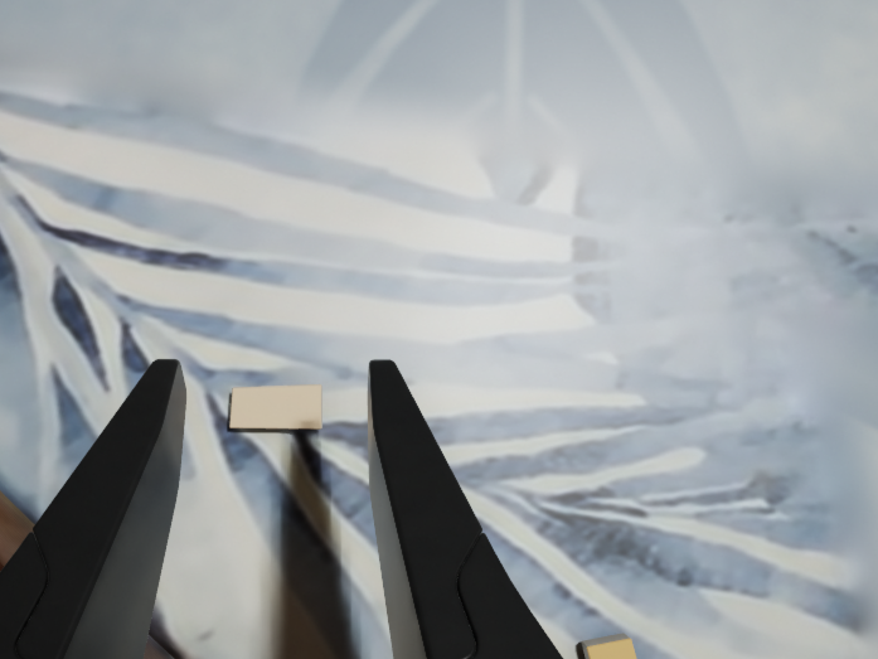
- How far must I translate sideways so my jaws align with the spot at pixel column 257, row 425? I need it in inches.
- 0.3 inches to the left
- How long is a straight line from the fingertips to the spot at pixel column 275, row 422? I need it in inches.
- ~1.7 inches
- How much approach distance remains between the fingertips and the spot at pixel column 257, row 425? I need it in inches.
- ~0.7 inches
